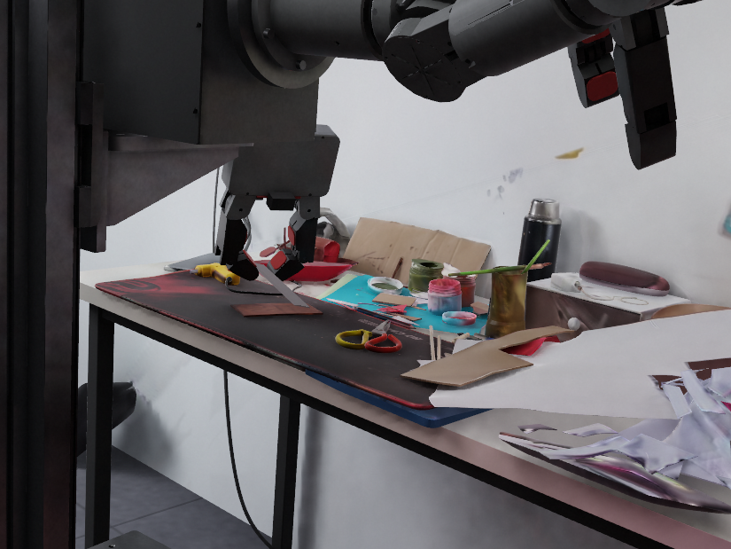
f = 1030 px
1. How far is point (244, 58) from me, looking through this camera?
1.04 m
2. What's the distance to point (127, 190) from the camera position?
1.12 m
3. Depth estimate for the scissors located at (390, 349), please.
1.54 m
